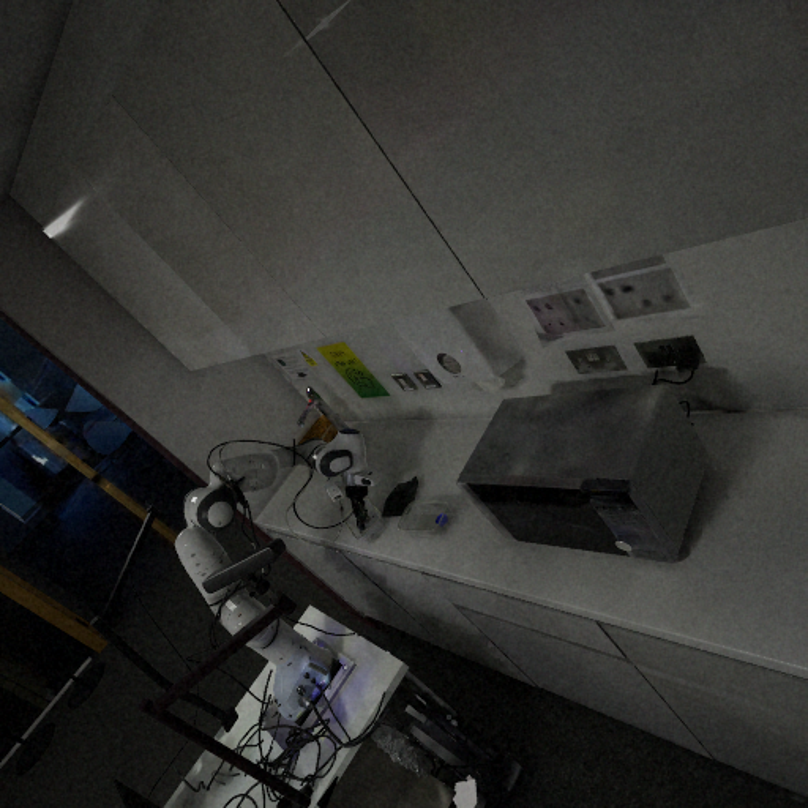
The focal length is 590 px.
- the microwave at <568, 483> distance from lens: 1.2 meters
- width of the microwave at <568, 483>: 0.5 meters
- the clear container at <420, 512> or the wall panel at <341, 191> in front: The wall panel
